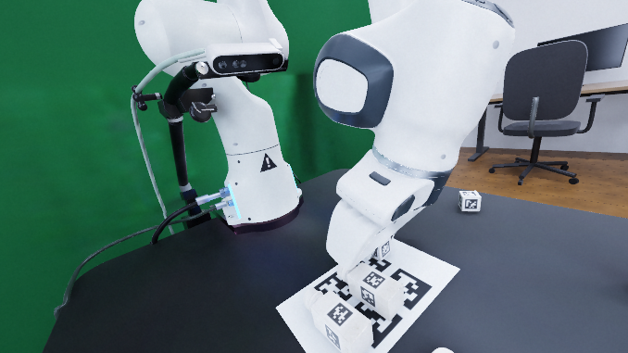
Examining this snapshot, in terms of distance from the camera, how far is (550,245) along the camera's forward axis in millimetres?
286

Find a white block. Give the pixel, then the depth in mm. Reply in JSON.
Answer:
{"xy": [357, 327], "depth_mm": 202}

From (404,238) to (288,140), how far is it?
852mm

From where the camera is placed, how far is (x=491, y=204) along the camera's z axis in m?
0.408

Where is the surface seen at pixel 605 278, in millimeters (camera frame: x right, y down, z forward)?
(331, 115, 228)

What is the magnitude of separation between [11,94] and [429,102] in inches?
37.08

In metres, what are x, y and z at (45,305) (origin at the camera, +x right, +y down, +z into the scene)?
(-0.783, 0.380, 0.682)

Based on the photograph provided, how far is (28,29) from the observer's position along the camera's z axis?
0.598 metres

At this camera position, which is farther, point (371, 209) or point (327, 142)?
point (327, 142)

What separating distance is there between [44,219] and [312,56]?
1135 millimetres

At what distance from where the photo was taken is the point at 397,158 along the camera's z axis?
0.208 metres

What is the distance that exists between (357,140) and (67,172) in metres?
1.261

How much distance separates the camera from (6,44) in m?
0.580

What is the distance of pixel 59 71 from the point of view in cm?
63.9

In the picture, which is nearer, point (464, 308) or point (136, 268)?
point (464, 308)

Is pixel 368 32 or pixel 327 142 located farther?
pixel 327 142

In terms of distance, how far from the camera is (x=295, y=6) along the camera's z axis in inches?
40.65

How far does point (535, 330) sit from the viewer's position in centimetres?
19.5
